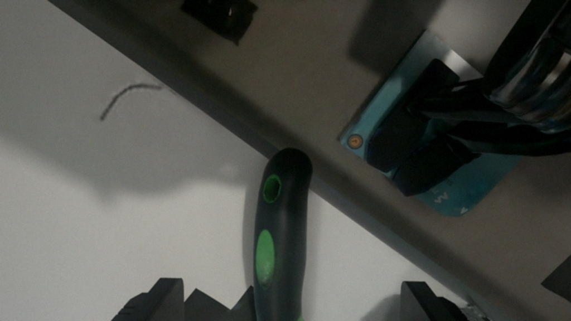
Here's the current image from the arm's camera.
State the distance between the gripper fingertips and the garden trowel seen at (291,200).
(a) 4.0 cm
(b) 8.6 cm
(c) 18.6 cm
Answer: b
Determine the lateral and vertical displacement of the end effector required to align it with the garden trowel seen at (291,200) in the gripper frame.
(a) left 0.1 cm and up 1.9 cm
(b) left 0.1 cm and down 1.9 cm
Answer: a
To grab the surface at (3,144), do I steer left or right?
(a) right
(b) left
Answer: b
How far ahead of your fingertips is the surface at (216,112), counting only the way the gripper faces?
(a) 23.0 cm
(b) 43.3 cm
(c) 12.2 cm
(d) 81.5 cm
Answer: c
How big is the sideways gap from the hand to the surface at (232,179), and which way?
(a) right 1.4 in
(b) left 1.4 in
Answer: b
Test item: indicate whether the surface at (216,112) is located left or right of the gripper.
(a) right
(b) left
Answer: b
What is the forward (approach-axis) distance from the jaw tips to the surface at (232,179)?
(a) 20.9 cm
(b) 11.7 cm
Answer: b
